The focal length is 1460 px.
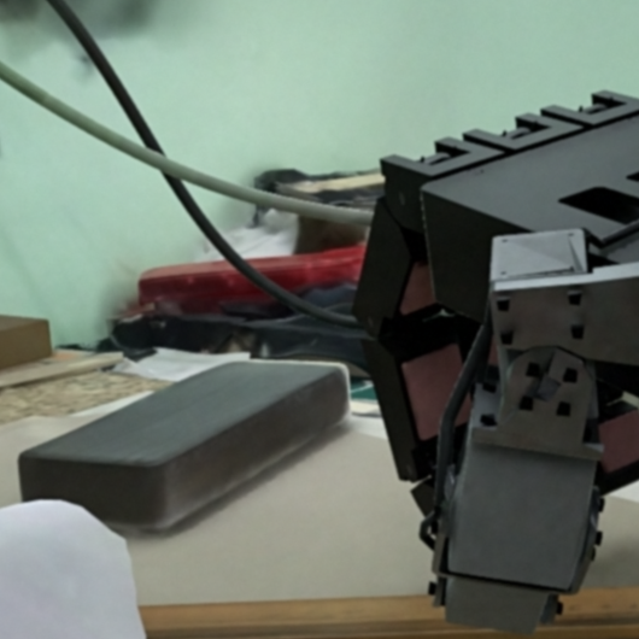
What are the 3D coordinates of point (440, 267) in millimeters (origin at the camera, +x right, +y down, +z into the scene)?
(38, -16, 451)

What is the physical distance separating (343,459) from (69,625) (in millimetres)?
294

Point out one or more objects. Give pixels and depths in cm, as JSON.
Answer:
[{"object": "long wooden ruler", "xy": [420, 621], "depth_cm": 48.5}, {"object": "dark grey block", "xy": [256, 424], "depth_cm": 67.9}]

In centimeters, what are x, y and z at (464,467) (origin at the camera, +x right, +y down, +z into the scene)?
(3.7, 3.8, 37.3)

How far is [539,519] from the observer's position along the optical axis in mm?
375

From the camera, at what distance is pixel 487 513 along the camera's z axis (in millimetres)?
376

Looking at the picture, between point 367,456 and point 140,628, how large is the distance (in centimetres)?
28.1

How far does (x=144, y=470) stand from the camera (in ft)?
1.989

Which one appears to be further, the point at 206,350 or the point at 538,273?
the point at 206,350

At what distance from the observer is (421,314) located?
1.716 feet

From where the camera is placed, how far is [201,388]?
0.729 m

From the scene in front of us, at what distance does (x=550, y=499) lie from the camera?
37.2cm

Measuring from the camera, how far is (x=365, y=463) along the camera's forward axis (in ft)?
2.291

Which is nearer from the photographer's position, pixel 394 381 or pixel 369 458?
pixel 394 381

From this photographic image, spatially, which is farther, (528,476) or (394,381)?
(394,381)

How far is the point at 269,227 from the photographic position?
1232mm

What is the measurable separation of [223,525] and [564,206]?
26.2cm

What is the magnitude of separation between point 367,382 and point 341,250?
0.202 metres
